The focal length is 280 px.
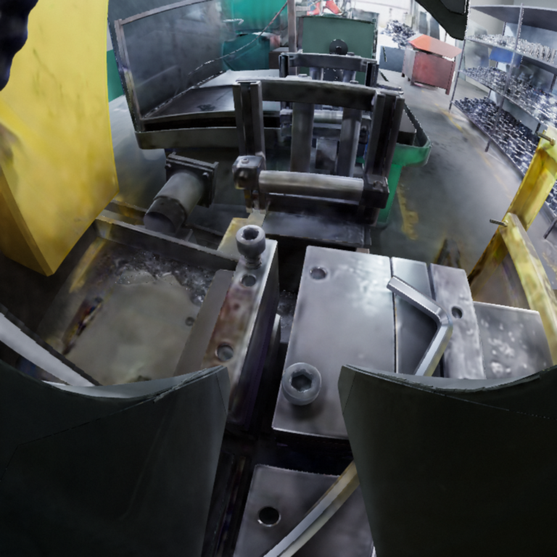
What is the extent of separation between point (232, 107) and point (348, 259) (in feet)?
4.645

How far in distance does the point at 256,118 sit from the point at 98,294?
18.24 inches

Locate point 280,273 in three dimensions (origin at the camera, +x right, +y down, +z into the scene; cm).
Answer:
(0.4, -1.0, 59.4)

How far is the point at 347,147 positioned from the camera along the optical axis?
0.421 meters

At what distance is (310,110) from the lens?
38.8cm

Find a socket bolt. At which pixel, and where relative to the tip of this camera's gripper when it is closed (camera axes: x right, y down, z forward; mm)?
(302, 384), offset (8, 14, 13)

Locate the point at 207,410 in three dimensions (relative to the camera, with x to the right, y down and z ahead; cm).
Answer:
(-1.9, 3.6, 6.9)

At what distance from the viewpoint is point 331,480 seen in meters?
0.093

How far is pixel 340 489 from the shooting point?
0.083 m

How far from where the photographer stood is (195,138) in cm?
122.1

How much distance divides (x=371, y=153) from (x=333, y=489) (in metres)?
0.408

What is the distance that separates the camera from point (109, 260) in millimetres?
565

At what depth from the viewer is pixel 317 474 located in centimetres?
9.5

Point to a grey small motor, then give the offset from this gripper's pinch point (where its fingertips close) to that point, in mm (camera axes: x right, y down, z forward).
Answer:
(176,204), offset (-284, -236, 630)

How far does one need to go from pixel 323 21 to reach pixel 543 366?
186.1 centimetres

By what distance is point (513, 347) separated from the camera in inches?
5.48

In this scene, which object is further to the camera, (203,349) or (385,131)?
(385,131)

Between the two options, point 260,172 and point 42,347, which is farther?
point 260,172
